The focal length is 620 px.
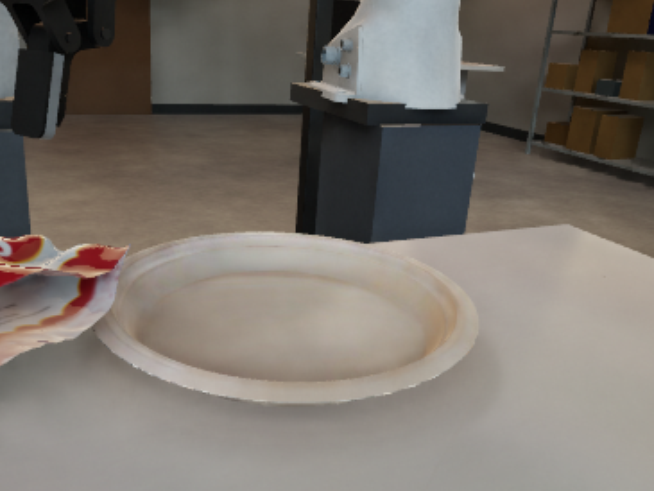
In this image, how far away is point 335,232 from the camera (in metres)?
0.793

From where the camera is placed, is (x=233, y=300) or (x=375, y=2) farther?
(x=375, y=2)

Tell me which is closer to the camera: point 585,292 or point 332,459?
point 332,459

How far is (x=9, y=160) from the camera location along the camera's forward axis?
0.511m

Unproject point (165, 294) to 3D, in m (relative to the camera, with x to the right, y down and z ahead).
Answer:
(-0.104, 0.032, 0.396)

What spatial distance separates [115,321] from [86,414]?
0.051 metres

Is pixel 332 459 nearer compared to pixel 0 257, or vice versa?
pixel 0 257

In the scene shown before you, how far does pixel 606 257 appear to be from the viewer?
1.759 feet

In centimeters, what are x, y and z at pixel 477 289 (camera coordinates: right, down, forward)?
(10.8, 3.1, 44.7)

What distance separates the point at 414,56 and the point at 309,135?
71.3 centimetres

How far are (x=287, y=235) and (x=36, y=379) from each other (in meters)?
0.207

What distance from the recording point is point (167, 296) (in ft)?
1.293

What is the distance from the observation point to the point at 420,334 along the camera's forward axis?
0.372 m

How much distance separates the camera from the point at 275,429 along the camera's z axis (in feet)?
0.909

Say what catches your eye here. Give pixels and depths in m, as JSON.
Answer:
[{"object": "beige plate", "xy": [257, 325], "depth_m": 0.361}]

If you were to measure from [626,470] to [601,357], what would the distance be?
0.341ft

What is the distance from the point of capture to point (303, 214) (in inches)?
56.87

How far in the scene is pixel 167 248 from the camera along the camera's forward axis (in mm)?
412
